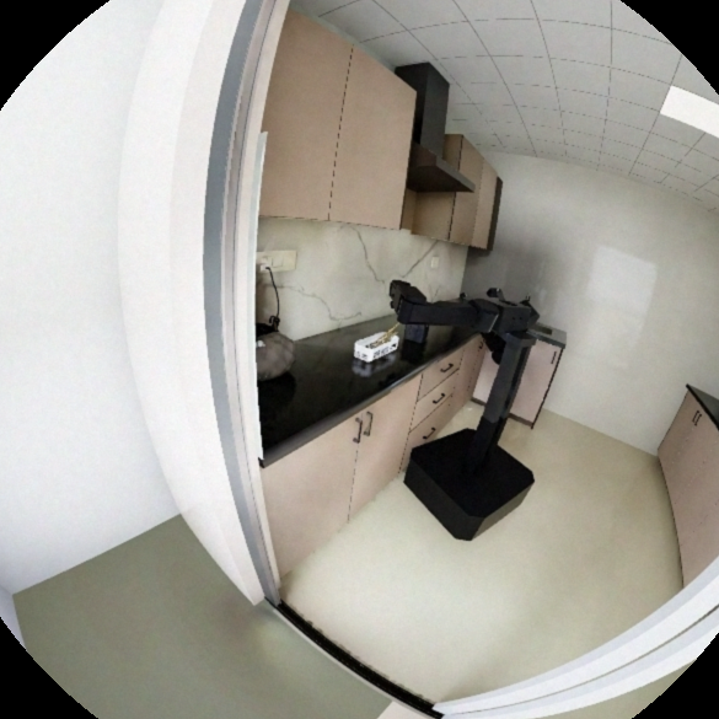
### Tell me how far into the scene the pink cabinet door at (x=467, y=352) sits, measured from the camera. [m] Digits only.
2.02

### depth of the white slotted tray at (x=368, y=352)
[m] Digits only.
1.29

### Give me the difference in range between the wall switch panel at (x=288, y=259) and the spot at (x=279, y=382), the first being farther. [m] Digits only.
0.17

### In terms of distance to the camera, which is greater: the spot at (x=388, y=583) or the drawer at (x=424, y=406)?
drawer at (x=424, y=406)

